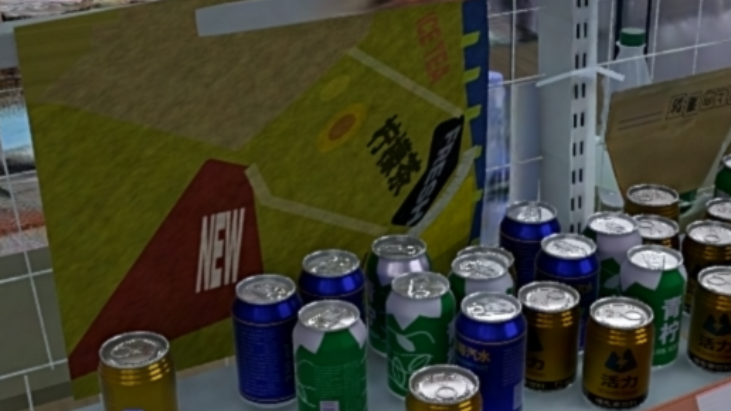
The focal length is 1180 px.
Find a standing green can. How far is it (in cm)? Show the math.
Pixel: (339, 357)
Edges: (294, 370), (366, 368)
Span in pixels = sqrt((366 - 294)**2 + (370 - 368)**2) = 72 px
Actual span ~ 6.4 cm
Depth = focal length * actual span / span in pixels = 1180 * 6.4 / 72 = 104.9 cm
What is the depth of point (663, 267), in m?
1.142
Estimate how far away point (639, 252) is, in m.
1.169
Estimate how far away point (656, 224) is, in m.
1.287
